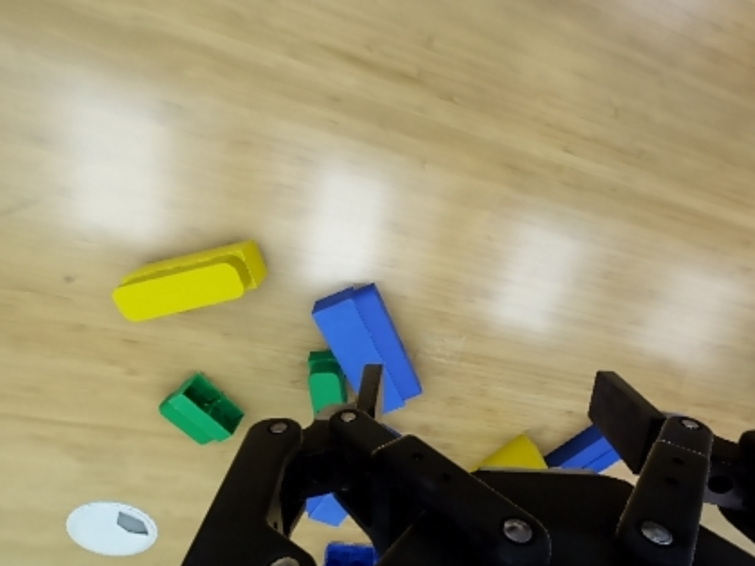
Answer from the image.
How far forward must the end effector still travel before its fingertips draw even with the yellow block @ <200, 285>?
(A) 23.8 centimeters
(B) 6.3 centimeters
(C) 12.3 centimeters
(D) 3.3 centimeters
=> (C) 12.3 centimeters
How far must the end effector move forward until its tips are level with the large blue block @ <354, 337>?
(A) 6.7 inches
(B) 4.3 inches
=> (A) 6.7 inches
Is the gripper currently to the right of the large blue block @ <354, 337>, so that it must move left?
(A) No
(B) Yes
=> (B) Yes
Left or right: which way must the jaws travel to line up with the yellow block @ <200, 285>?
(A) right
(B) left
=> (B) left
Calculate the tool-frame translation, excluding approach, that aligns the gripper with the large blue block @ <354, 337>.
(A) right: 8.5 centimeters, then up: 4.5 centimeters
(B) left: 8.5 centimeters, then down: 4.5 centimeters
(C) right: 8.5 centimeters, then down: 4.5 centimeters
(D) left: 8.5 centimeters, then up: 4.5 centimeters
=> (B) left: 8.5 centimeters, then down: 4.5 centimeters
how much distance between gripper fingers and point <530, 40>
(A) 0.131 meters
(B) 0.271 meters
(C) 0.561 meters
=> (B) 0.271 meters
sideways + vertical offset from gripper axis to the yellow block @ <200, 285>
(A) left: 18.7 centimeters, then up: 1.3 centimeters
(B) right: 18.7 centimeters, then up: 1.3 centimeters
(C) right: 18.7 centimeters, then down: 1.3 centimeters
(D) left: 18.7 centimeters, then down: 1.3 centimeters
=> (A) left: 18.7 centimeters, then up: 1.3 centimeters
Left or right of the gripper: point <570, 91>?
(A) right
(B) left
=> (A) right
